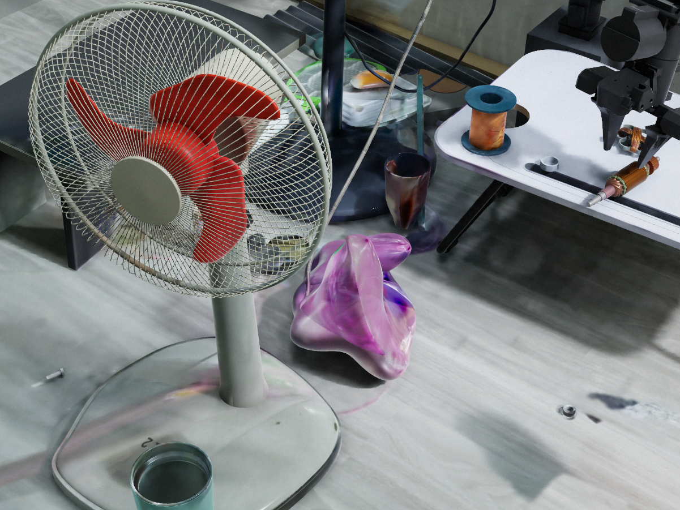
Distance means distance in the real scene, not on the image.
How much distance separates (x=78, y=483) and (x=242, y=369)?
25.6cm

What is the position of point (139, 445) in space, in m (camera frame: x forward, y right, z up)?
(1.478, -0.264, -0.251)

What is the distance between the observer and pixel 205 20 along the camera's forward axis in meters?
2.025

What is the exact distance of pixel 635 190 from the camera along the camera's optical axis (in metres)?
1.590

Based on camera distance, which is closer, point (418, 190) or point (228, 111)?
point (228, 111)

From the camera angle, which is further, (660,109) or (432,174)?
(432,174)

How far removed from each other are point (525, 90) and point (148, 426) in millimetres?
800

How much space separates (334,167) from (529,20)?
0.567 meters

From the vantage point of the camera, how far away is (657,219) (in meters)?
1.536

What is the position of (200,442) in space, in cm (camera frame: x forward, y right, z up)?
(147.3, -18.3, -24.6)

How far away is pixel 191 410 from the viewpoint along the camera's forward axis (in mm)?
1512

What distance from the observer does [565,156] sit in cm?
165.6

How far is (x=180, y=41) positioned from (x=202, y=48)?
47 mm

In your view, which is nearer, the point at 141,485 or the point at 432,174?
the point at 141,485

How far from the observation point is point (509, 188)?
2.004 m

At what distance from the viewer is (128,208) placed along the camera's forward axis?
115.0 centimetres

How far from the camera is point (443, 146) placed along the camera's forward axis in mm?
1673
